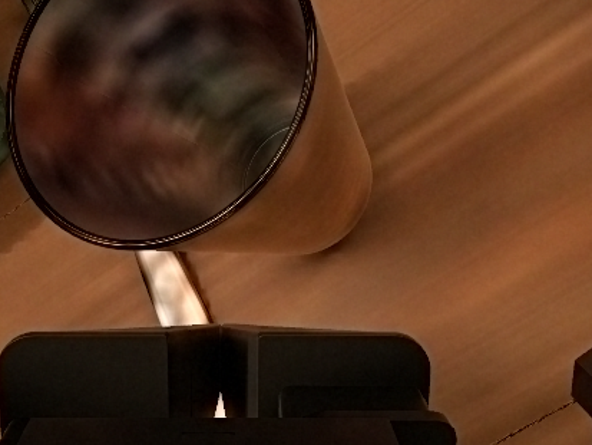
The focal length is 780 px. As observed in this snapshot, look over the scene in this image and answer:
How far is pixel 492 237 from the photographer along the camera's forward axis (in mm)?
234

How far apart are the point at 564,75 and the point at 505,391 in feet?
0.307

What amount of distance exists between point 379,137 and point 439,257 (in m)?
0.043

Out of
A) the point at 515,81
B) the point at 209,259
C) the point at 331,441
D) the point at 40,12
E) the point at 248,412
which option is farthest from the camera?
the point at 209,259

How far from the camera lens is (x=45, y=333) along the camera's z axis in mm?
127

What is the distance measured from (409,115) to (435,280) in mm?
53

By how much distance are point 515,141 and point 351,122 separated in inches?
2.45

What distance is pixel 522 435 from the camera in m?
0.222

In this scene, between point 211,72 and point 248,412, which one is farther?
point 211,72

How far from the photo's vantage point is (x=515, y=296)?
229mm

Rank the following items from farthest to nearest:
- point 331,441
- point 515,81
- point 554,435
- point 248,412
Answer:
point 515,81 → point 554,435 → point 248,412 → point 331,441

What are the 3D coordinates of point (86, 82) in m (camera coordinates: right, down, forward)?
(-0.053, -0.036, 0.195)

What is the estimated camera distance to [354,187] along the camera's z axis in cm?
21.8

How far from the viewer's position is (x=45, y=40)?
180mm

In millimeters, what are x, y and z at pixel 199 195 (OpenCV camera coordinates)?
(-29, -8, 237)

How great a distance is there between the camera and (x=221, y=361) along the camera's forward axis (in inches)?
7.38

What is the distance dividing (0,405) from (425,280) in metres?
0.141

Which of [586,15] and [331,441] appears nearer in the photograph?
[331,441]

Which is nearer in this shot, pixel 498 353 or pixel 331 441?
pixel 331 441

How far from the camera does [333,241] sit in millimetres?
241

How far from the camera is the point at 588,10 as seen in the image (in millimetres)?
237

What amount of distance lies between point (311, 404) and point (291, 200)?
5.7 centimetres

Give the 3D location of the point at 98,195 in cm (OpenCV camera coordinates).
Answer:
(-4.8, -0.6, 18.8)
